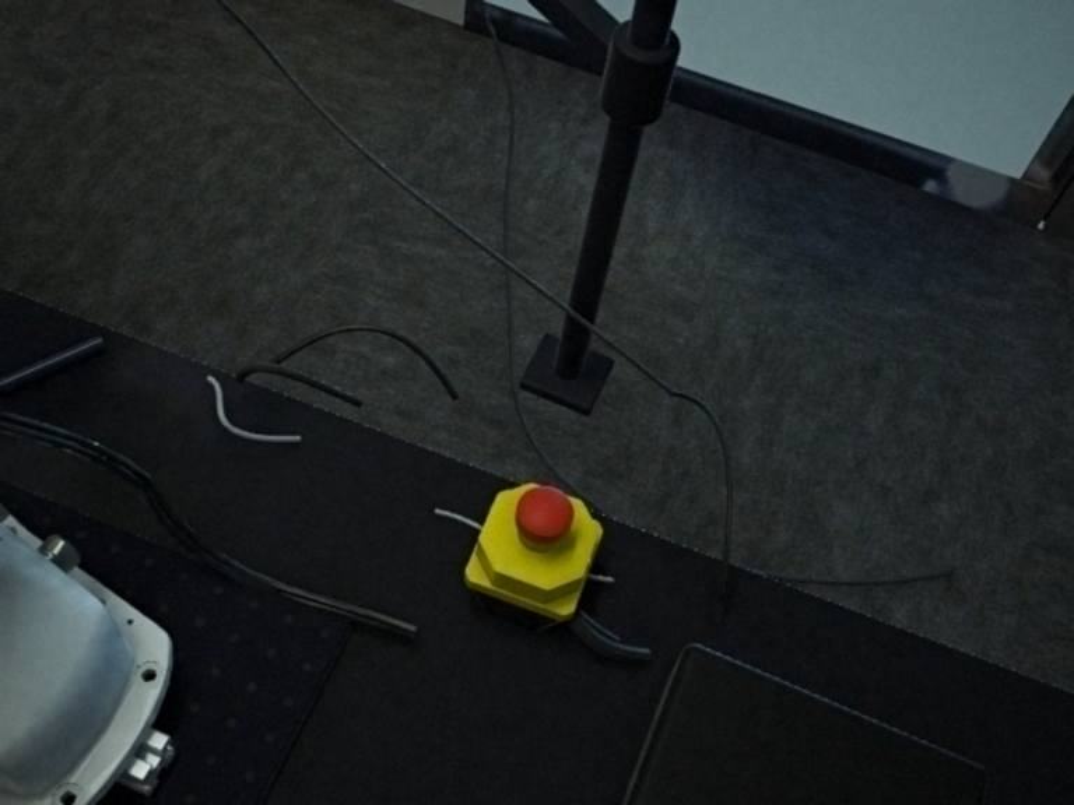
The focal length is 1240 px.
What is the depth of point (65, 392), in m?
0.905
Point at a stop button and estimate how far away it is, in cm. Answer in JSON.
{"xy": [527, 589], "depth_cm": 79.8}
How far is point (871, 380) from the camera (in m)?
2.088
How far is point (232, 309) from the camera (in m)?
2.009
